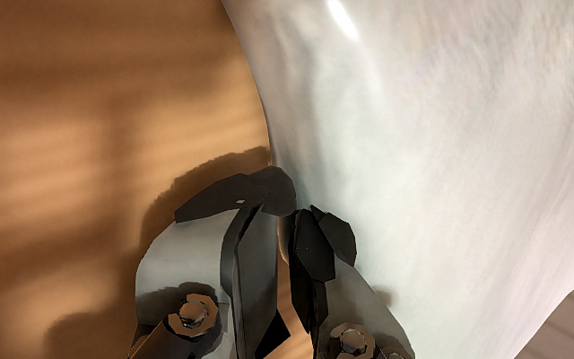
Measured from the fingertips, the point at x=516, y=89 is 7.3 cm away.
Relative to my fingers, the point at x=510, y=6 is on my right.
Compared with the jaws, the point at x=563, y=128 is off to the right.
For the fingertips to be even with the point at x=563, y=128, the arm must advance 2.2 cm.
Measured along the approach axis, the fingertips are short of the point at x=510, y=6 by 1.8 cm.
